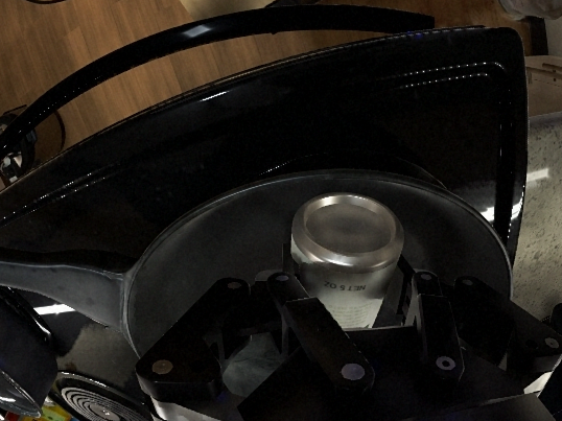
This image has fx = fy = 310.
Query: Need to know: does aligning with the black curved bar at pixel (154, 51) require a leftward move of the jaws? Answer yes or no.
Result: Yes
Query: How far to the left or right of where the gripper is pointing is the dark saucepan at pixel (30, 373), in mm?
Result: Left 329 mm
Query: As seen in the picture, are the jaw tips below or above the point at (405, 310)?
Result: Above
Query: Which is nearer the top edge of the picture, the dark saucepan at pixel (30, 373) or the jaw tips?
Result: The jaw tips
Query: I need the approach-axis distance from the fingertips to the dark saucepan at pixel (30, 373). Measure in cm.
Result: 2.2 cm
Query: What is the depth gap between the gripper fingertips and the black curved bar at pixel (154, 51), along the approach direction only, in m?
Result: 0.088 m
